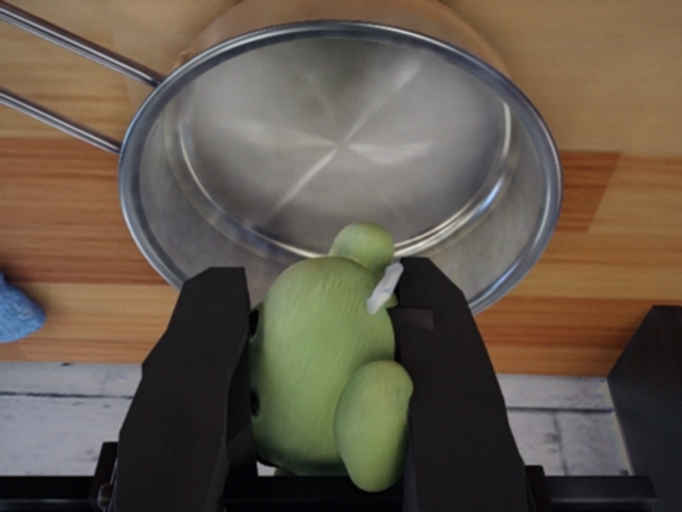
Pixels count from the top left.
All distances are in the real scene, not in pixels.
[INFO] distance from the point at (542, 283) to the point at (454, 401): 122 millimeters.
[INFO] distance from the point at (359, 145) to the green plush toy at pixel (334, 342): 77 millimeters.
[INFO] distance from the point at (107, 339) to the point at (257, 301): 85 millimeters.
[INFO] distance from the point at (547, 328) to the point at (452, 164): 84 millimeters.
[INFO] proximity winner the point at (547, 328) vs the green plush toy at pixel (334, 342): The green plush toy at pixel (334, 342).
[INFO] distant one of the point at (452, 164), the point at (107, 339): The point at (107, 339).
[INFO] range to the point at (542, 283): 202 millimeters.
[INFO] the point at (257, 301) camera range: 176 millimeters.
